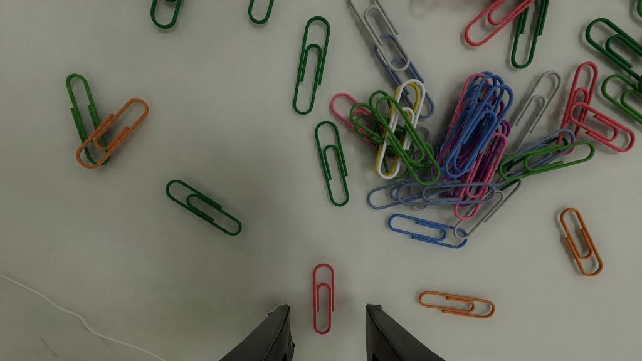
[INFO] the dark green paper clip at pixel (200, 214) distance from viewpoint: 0.089 meters
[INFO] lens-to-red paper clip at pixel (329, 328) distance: 0.098 meters
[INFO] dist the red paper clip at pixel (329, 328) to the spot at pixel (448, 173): 0.075 meters
